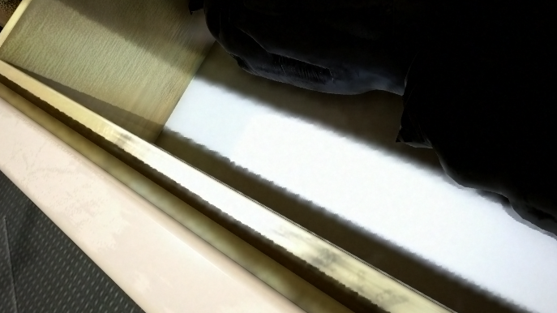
Which one's further back, the point at <195, 104> or the dark trousers seen at <336, 53>?
point at <195, 104>
What is the depth value of the point at <227, 60> in cm? Number only.
36.1
The point at <474, 118> vs the point at <194, 272>, which is nearer the lens?
point at <194, 272>
